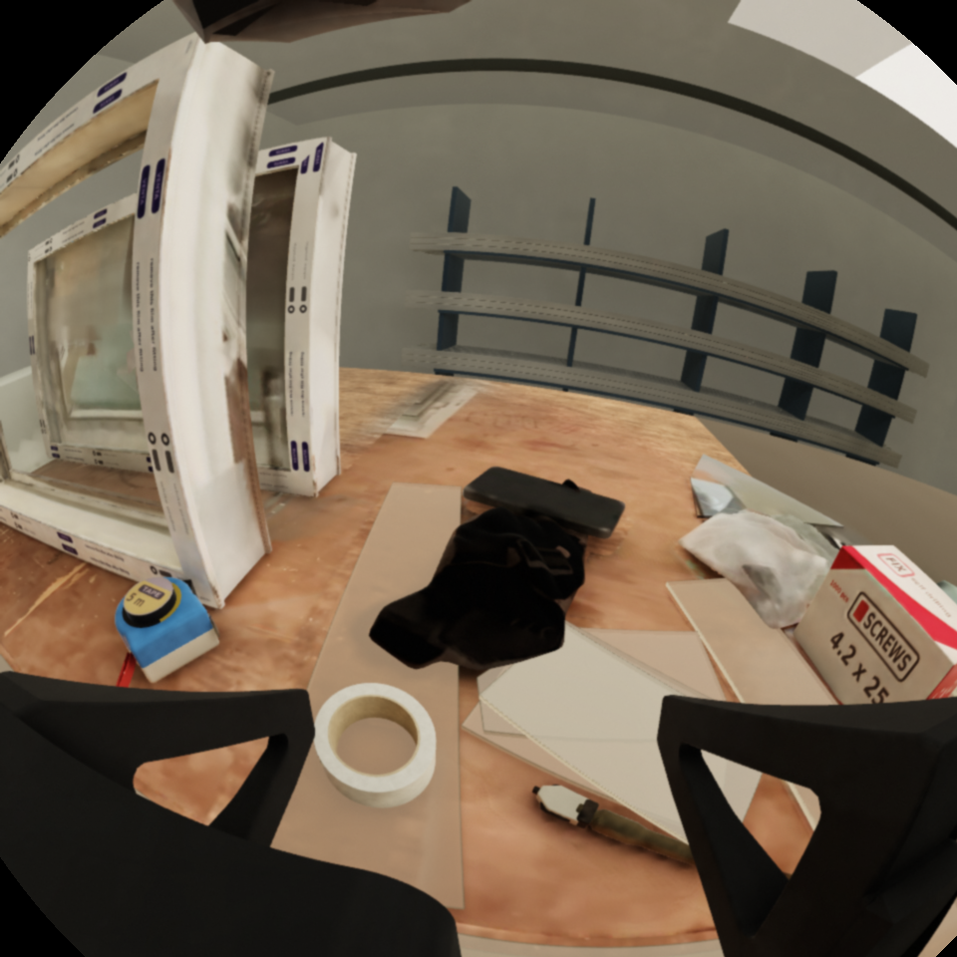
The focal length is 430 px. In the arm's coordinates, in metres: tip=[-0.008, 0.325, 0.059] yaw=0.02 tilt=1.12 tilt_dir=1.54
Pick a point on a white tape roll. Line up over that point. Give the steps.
White tape roll: at (369, 695)
Where the gripper would land: (466, 845)
Error right in the picture ~ -0.054 m
Error up in the picture ~ 0.064 m
Picture right, in the arm's axes = (cos(yaw), sin(yaw)) = (cos(0.02), sin(0.02)) = (1.000, 0.020)
Picture up, in the arm's axes = (-sin(yaw), cos(yaw)) = (-0.020, 1.000)
Move = error right * picture right + error up * picture up = -0.054 * (1.000, 0.020) + 0.064 * (-0.020, 1.000) = (-0.055, 0.063) m
Target = tip + move = (-0.008, 0.325) + (-0.055, 0.063) = (-0.063, 0.388) m
Length of the move = sqrt((-0.055)**2 + 0.063**2) = 0.084 m
Lined up before moving (within 0.02 m)? 0.084 >= 0.02, so no
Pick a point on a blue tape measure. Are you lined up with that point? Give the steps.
Blue tape measure: at (175, 633)
Where the gripper would land: (466, 845)
Error right in the picture ~ -0.182 m
Error up in the picture ~ 0.073 m
Picture right, in the arm's axes = (cos(yaw), sin(yaw)) = (cos(0.02), sin(0.02)) = (1.000, 0.020)
Picture up, in the arm's axes = (-sin(yaw), cos(yaw)) = (-0.020, 1.000)
Move = error right * picture right + error up * picture up = -0.182 * (1.000, 0.020) + 0.073 * (-0.020, 1.000) = (-0.183, 0.069) m
Target = tip + move = (-0.008, 0.325) + (-0.183, 0.069) = (-0.191, 0.394) m
Length of the move = sqrt((-0.183)**2 + 0.069**2) = 0.196 m
Lined up (within 0.02 m)? 0.196 >= 0.02, so no
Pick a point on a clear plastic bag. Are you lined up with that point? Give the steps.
Clear plastic bag: at (778, 580)
Where the gripper would land: (466, 845)
Error right in the picture ~ 0.248 m
Error up in the picture ~ 0.188 m
Picture right, in the arm's axes = (cos(yaw), sin(yaw)) = (cos(0.02), sin(0.02)) = (1.000, 0.020)
Picture up, in the arm's axes = (-sin(yaw), cos(yaw)) = (-0.020, 1.000)
Move = error right * picture right + error up * picture up = 0.248 * (1.000, 0.020) + 0.188 * (-0.020, 1.000) = (0.244, 0.193) m
Target = tip + move = (-0.008, 0.325) + (0.244, 0.193) = (0.236, 0.518) m
Length of the move = sqrt(0.244**2 + 0.193**2) = 0.311 m
Lined up (within 0.02 m)? 0.311 >= 0.02, so no
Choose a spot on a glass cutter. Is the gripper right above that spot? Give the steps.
Glass cutter: at (580, 814)
Where the gripper would land: (466, 845)
Error right in the picture ~ 0.050 m
Error up in the picture ~ 0.014 m
Picture right, in the arm's axes = (cos(yaw), sin(yaw)) = (cos(0.02), sin(0.02)) = (1.000, 0.020)
Picture up, in the arm's axes = (-sin(yaw), cos(yaw)) = (-0.020, 1.000)
Move = error right * picture right + error up * picture up = 0.050 * (1.000, 0.020) + 0.014 * (-0.020, 1.000) = (0.050, 0.015) m
Target = tip + move = (-0.008, 0.325) + (0.050, 0.015) = (0.042, 0.340) m
Length of the move = sqrt(0.050**2 + 0.015**2) = 0.052 m
Lined up (within 0.02 m)? 0.052 >= 0.02, so no
